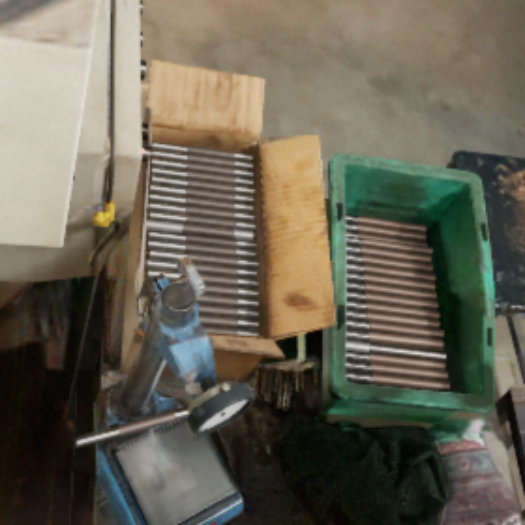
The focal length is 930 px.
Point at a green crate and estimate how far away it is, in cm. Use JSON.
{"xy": [475, 362], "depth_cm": 108.8}
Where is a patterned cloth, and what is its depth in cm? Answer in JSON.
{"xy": [477, 482], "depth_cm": 109.9}
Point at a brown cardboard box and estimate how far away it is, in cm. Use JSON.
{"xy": [293, 261], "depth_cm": 107.3}
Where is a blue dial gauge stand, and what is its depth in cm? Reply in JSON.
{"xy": [143, 484], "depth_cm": 95.5}
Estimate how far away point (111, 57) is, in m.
0.999
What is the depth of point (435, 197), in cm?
120.2
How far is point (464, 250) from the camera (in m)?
1.167
